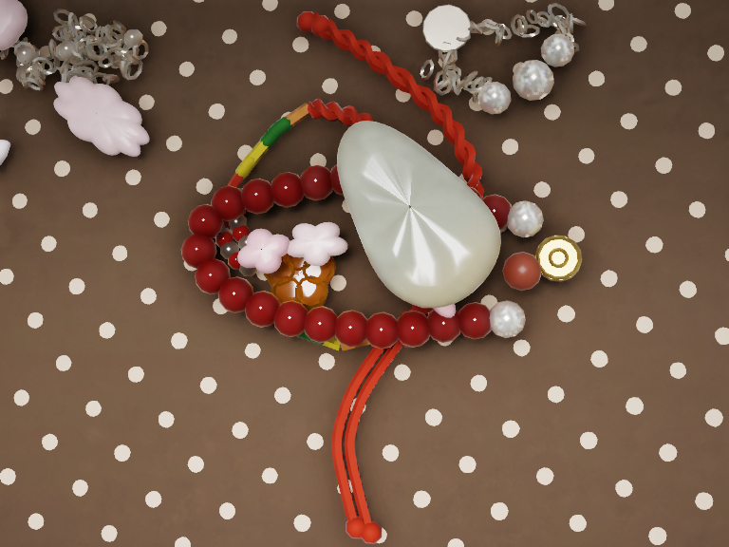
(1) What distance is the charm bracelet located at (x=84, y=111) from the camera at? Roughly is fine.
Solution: 25cm.
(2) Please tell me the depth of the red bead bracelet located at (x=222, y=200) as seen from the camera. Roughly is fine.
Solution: 23cm.
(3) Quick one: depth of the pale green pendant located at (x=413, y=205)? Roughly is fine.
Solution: 22cm.
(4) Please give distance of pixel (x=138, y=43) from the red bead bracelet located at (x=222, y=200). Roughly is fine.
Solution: 4cm.
